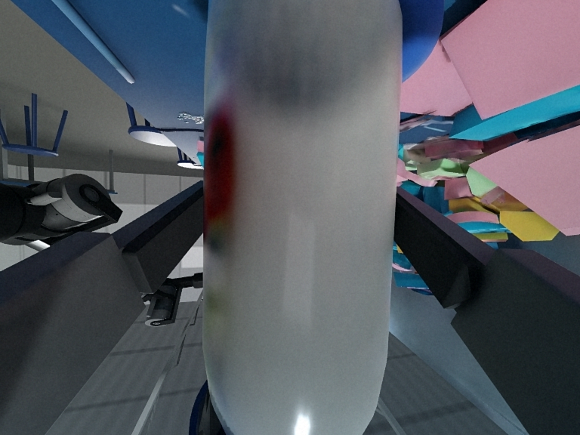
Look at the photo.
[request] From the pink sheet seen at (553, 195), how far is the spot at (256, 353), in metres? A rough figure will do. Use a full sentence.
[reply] The spot at (256, 353) lies at a distance from the pink sheet seen at (553, 195) of about 0.36 m.
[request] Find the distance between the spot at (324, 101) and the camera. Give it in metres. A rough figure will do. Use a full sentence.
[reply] The camera is separated from the spot at (324, 101) by 0.04 m.
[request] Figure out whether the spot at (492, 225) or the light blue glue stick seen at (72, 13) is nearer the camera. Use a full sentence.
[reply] Weighing the light blue glue stick seen at (72, 13) against the spot at (492, 225) for camera distance, the nearer is the light blue glue stick seen at (72, 13).
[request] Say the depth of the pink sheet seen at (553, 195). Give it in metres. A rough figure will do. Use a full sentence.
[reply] Seen from the camera, the pink sheet seen at (553, 195) lies at a depth of 0.23 m.
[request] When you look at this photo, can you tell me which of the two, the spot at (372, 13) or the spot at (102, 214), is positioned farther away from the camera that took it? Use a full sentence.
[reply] Of the spot at (372, 13) and the spot at (102, 214), the camera is farther from the spot at (102, 214).
